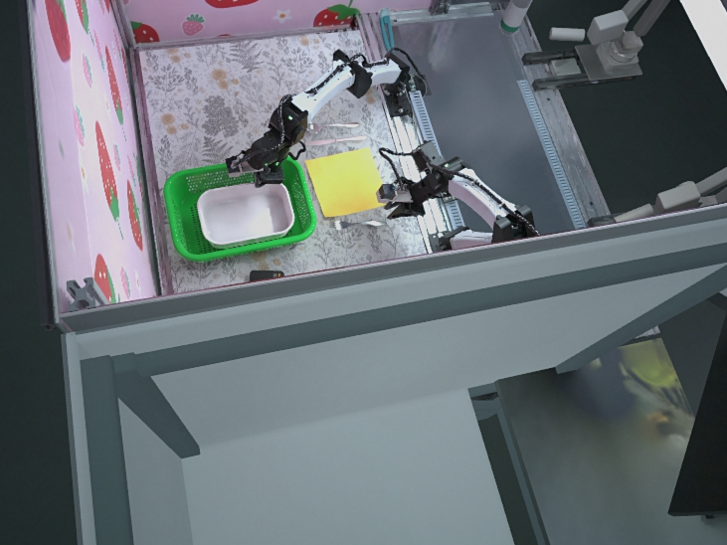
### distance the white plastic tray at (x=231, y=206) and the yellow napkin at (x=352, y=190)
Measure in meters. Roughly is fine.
0.4 metres

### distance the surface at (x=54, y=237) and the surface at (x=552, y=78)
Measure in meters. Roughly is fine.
1.8 metres

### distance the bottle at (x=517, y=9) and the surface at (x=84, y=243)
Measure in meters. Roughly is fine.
1.7 metres

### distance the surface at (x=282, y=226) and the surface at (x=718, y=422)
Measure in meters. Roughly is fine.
1.1 metres

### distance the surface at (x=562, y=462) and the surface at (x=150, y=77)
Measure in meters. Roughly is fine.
1.6 metres

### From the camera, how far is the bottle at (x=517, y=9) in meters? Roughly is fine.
2.1 metres

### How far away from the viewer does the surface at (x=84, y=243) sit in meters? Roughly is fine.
0.9 metres

